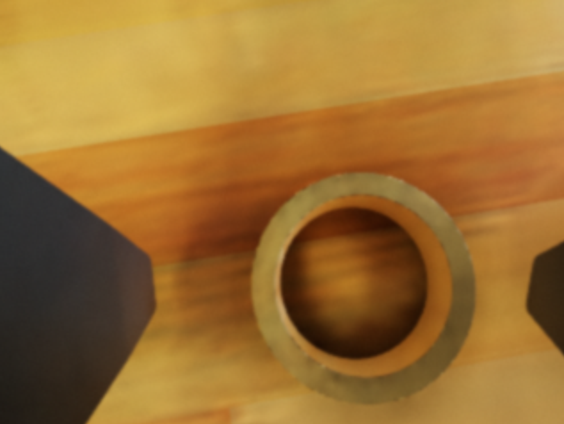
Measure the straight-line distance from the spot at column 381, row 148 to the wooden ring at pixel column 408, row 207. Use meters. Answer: Around 0.023 meters.
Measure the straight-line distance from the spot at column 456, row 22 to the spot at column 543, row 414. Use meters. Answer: Around 0.090 meters.
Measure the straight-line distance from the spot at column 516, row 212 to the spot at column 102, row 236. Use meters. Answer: Around 0.085 meters.
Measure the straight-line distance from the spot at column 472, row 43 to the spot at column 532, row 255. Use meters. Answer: Around 0.052 meters.
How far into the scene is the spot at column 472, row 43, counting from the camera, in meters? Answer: It's roughly 0.100 meters from the lens.
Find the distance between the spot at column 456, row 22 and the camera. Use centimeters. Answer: Looks like 10.1 centimeters.
